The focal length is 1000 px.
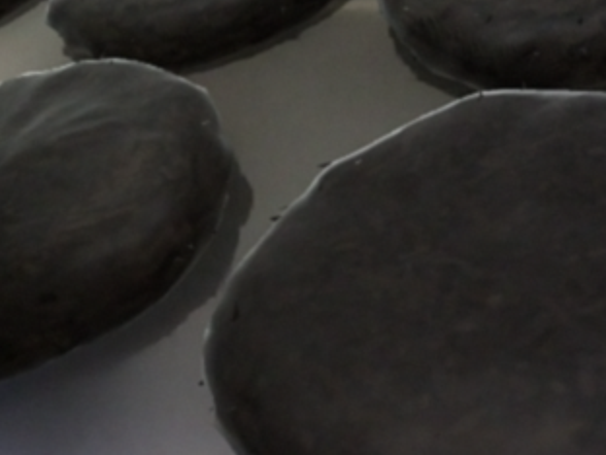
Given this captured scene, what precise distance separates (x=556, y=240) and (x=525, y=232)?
0.037 ft

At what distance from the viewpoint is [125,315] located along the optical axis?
1.309ft

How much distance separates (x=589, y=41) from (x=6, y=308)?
0.26m

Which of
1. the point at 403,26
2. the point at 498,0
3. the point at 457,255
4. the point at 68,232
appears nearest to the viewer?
the point at 457,255

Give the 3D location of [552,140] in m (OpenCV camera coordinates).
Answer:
(0.090, -0.031, 0.355)

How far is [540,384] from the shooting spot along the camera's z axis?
0.28 meters

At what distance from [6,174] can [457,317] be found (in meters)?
0.24

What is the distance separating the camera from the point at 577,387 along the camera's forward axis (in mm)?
272

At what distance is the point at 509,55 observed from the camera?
0.43 meters

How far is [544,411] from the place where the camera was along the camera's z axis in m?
0.27

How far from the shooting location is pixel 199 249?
41.5 centimetres

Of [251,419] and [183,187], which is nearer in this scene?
[251,419]

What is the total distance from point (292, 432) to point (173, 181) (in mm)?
150

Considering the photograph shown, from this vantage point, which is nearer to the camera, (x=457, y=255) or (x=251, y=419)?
(x=251, y=419)

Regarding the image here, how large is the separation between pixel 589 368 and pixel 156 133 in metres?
0.24

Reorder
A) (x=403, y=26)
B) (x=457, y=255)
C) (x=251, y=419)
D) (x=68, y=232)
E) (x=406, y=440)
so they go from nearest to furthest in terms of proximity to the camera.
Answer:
(x=406, y=440) → (x=251, y=419) → (x=457, y=255) → (x=68, y=232) → (x=403, y=26)

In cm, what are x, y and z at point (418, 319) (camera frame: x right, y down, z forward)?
(3.6, 2.9, 31.0)

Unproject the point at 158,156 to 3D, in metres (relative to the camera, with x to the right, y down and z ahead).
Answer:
(-0.062, -0.030, 0.430)

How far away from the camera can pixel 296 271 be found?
0.35 m

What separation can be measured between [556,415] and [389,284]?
0.257 feet

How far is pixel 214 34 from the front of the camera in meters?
0.55

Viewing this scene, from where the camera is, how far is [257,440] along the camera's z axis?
30.7 centimetres

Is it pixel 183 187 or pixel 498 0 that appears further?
pixel 498 0
